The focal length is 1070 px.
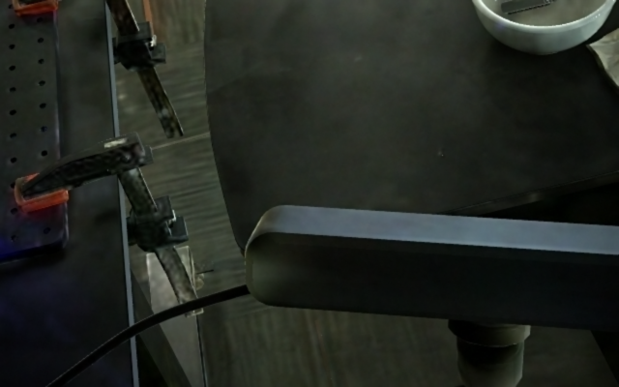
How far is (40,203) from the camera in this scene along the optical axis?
0.81 m

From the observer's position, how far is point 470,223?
38.8 cm

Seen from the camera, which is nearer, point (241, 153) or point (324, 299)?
point (324, 299)

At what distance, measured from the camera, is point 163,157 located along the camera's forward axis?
6.158ft

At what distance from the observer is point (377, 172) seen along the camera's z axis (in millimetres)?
906

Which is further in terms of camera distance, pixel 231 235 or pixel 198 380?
pixel 231 235

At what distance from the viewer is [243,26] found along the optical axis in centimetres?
102.8

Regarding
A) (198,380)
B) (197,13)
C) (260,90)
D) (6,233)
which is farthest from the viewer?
(197,13)

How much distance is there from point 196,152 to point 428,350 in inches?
22.08

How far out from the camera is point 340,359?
1604 millimetres

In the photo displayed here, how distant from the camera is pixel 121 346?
2.473 feet

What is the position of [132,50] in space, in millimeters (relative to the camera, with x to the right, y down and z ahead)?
(-166, -134, 1002)

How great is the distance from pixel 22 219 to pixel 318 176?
0.25m

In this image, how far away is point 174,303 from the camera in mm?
1608

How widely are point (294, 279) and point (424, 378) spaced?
4.022ft

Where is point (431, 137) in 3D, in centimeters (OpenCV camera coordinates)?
(10.5, -4.8, 91.9)

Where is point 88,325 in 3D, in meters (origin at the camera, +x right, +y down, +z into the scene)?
(-0.159, 0.095, 0.767)

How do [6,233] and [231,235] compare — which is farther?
[231,235]

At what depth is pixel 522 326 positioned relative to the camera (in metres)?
0.38

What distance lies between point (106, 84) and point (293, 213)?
0.54m

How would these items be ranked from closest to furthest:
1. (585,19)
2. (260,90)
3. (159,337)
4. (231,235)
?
(585,19)
(260,90)
(159,337)
(231,235)

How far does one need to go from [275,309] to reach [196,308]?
1.28 m

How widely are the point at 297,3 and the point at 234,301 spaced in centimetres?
75.0
